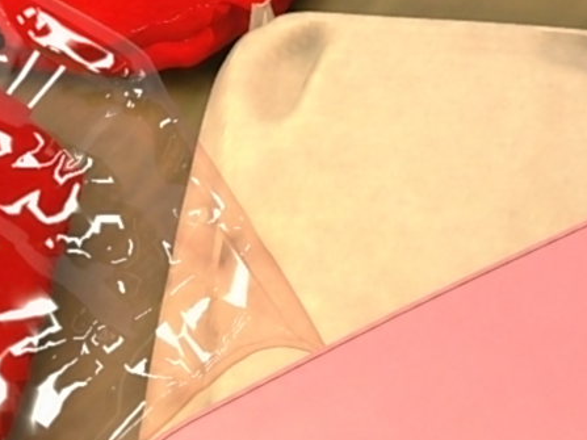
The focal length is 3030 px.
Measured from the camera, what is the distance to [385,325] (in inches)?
16.87

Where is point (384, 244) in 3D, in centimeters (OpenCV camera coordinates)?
(1.7, 0.5, 58.8)

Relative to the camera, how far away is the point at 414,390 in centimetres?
42.1

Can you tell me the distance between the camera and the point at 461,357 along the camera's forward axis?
0.424 meters

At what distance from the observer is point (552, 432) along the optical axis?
416 millimetres

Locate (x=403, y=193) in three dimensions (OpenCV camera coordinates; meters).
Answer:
(0.022, -0.005, 0.594)

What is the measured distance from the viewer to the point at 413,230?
589mm

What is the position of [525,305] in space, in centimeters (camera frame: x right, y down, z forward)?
(3.3, 1.2, 42.9)

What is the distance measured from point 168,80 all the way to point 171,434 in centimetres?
21.7

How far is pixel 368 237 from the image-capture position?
589 mm

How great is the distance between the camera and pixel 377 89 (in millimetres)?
608

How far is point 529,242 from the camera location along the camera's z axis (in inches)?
23.14

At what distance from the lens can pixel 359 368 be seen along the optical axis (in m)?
0.424
